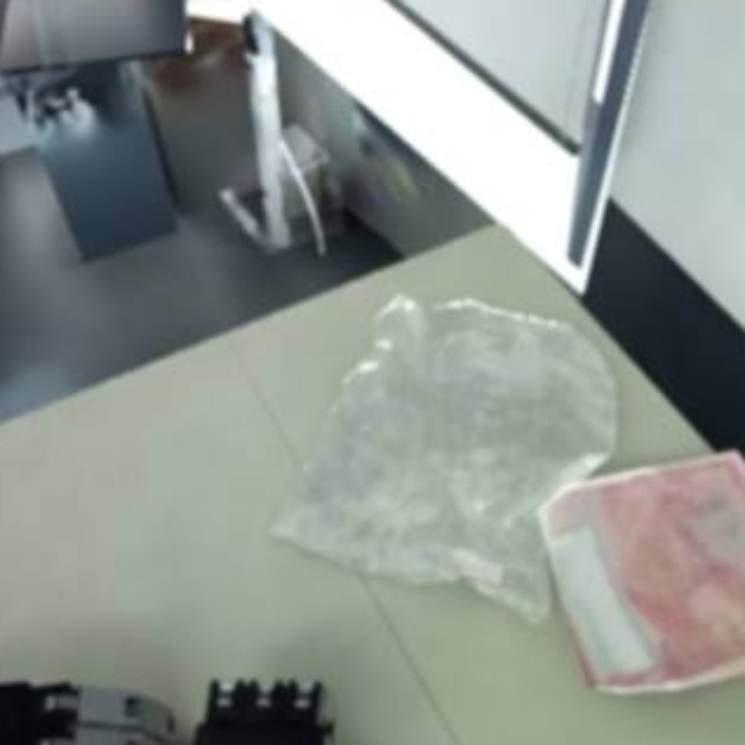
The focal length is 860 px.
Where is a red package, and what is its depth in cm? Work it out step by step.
Position in the image: (647, 600)
Opposite edges: (664, 465), (717, 679)
Apparent size = sqrt((717 - 664)^2 + (679 - 465)^2) = 220 px
Actual size: about 19.8 cm
Distance from the camera = focal length * actual size / apparent size = 860 * 19.8 / 220 = 77.4 cm
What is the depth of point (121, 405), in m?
1.007
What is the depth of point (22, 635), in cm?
83.9
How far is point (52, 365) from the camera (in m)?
2.009
